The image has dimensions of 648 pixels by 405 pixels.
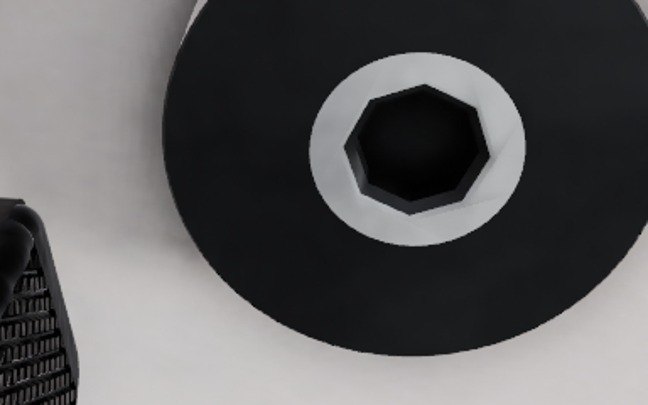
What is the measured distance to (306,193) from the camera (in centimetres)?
11.7

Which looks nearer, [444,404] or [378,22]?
[378,22]

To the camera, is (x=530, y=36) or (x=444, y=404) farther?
(x=444, y=404)

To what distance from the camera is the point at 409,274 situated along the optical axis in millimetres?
121

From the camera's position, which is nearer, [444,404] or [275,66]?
[275,66]

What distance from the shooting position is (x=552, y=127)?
112 millimetres

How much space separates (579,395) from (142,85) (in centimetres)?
7.0

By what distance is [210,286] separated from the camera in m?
0.140

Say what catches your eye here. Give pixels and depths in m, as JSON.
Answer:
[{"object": "lid", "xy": [412, 68], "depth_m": 0.109}]

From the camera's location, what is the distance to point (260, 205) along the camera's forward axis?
117 millimetres

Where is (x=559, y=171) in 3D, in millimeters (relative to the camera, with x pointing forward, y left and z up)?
(114, -24, 3)

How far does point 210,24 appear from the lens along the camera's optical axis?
0.108 meters

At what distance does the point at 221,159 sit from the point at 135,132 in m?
0.019

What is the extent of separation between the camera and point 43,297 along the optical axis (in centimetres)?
8.9

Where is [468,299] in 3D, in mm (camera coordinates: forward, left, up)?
(123, -16, -11)

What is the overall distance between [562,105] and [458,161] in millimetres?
14

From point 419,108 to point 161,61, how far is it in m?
0.030

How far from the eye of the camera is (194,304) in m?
0.141
